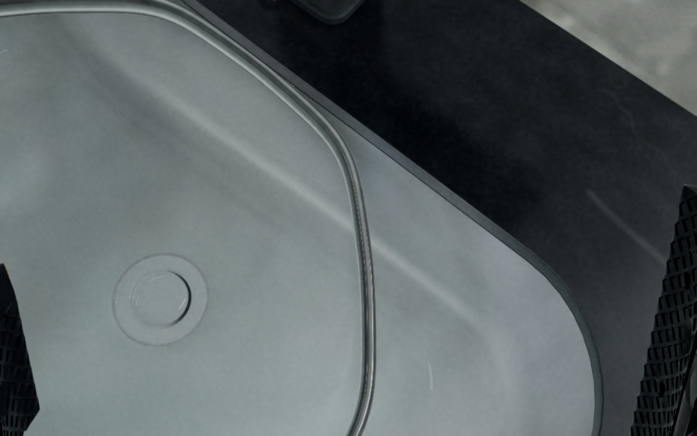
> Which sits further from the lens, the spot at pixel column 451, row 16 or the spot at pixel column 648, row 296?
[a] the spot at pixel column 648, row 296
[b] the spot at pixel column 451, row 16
b
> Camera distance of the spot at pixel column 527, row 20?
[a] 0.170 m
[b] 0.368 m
b
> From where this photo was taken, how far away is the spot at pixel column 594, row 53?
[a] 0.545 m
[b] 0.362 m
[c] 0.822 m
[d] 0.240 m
b
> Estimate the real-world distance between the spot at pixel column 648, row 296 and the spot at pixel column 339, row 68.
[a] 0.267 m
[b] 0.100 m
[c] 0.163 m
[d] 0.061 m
c
